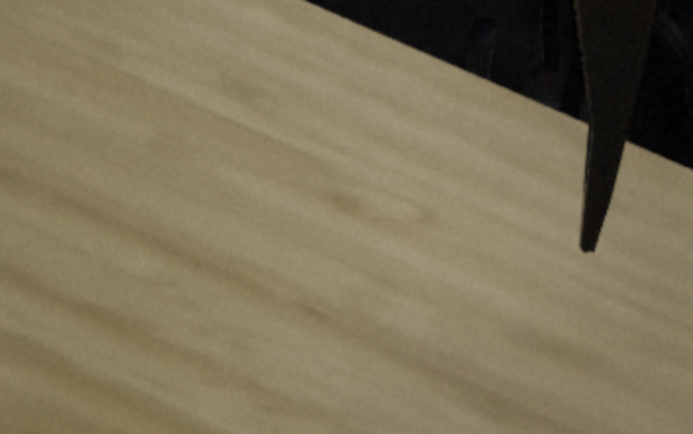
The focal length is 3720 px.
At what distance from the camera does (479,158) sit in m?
0.984

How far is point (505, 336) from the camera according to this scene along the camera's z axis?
3.099 ft

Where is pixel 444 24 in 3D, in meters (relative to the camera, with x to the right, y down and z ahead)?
(0.055, -0.108, 2.089)

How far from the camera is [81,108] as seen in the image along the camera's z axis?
0.986 metres

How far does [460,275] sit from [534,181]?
0.040 metres

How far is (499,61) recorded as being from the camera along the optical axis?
2.073 m

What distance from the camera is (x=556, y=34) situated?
1.107 m

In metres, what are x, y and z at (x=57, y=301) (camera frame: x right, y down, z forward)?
(-0.073, 0.021, 0.942)

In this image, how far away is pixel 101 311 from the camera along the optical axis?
941mm

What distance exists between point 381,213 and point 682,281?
3.15 inches

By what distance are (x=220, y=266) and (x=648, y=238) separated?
0.369 ft

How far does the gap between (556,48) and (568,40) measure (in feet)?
0.050

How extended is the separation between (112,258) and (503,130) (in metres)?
0.114

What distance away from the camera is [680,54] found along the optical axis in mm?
1269

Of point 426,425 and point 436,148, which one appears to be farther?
point 436,148

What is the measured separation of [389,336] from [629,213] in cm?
7.8

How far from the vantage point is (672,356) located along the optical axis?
0.944 m

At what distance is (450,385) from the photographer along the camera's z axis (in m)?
0.933

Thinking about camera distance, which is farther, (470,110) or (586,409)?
(470,110)

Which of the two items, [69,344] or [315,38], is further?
[315,38]

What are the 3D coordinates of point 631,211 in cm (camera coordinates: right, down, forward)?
(7.5, -0.2, 97.6)
